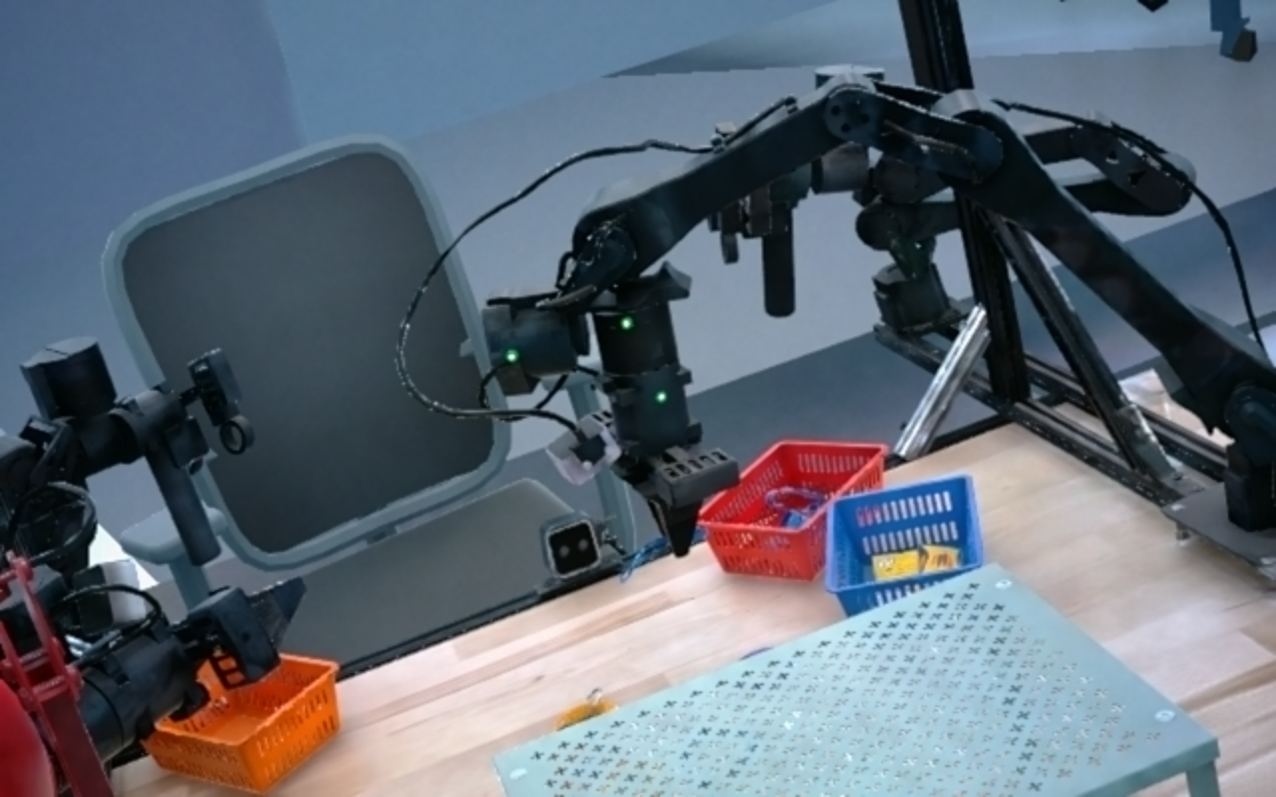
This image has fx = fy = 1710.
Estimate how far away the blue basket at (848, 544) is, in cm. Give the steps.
True span ≈ 11.6 cm
Opposite edges: (825, 561), (980, 532)
Apparent span = √((980 - 825)² + (561 - 532)²) = 158 px
Distance from the camera = focal length × true span / apparent span = 1710 × 11.6 / 158 = 125.5 cm
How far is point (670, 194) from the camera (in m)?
1.174
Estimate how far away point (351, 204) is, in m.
2.504
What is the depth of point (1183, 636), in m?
1.174
